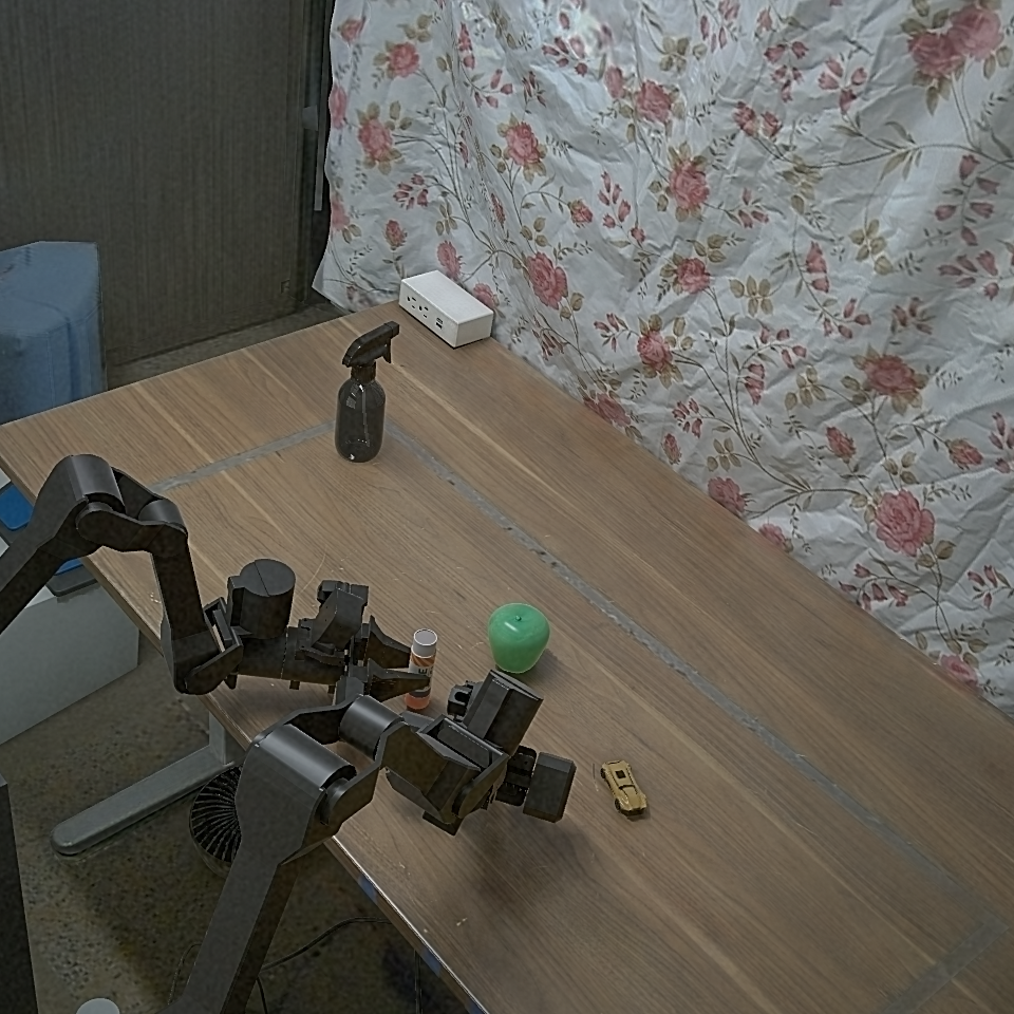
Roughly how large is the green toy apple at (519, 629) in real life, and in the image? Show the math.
Real span: about 7.8 cm
Endpoints: (519, 603), (519, 672)
Apparent span = 672 - 603 = 69 px
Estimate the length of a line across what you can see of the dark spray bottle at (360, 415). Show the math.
Real span: about 18.3 cm
Endpoints: (353, 462), (373, 329)
Apparent span = sqrt((373 - 353)^2 + (462 - 329)^2) = 134 px
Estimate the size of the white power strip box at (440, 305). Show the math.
Real span: about 15.3 cm
Endpoints: (404, 278), (483, 338)
Apparent span = sqrt((483 - 404)^2 + (338 - 278)^2) = 99 px
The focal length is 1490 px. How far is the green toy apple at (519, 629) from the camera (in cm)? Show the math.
Distance = focal length * real span / apparent span = 1490 * 7.8 / 69 = 168.4 cm
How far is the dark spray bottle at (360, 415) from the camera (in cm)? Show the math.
Distance = focal length * real span / apparent span = 1490 * 18.3 / 134 = 203.5 cm
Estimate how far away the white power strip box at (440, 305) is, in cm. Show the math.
Distance = focal length * real span / apparent span = 1490 * 15.3 / 99 = 230.3 cm
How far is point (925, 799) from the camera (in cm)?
160.9
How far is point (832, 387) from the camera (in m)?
1.744
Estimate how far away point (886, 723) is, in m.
1.692
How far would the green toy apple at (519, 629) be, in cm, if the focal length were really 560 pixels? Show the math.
Distance = focal length * real span / apparent span = 560 * 7.8 / 69 = 63.3 cm
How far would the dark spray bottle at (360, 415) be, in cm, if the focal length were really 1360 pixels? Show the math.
Distance = focal length * real span / apparent span = 1360 * 18.3 / 134 = 185.7 cm
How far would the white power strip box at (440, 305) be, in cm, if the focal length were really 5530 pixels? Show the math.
Distance = focal length * real span / apparent span = 5530 * 15.3 / 99 = 854.6 cm
